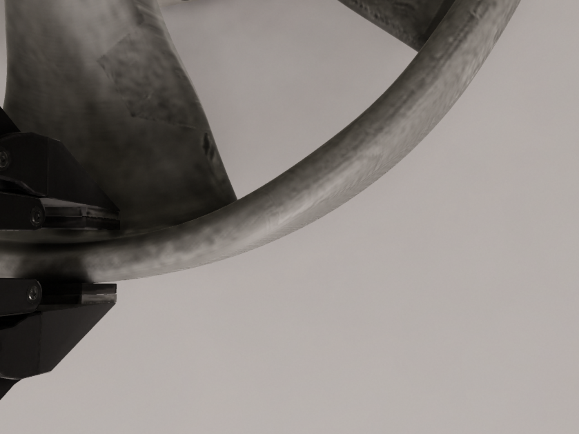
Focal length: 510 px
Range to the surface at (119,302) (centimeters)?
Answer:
25.6 cm.
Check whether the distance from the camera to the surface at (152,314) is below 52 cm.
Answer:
Yep.
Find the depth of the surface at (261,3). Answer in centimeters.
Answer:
24.8 cm.
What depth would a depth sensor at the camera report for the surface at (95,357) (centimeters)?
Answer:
25.7 cm.
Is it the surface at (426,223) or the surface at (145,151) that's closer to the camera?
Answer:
The surface at (145,151).
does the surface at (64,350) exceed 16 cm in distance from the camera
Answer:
Nope.
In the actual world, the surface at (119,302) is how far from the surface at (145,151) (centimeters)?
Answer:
11.2 cm.
